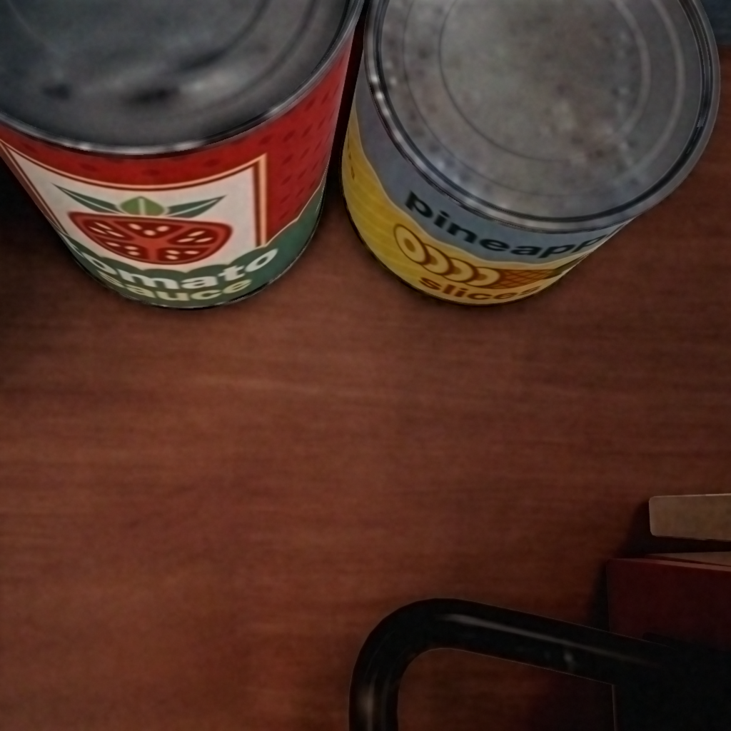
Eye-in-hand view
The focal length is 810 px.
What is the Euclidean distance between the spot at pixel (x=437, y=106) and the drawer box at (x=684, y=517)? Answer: 10cm.
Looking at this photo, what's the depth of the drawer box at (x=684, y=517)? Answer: 16cm.
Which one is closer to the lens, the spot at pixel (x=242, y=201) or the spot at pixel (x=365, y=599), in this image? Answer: The spot at pixel (x=242, y=201).
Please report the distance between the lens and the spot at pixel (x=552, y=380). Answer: 19cm.
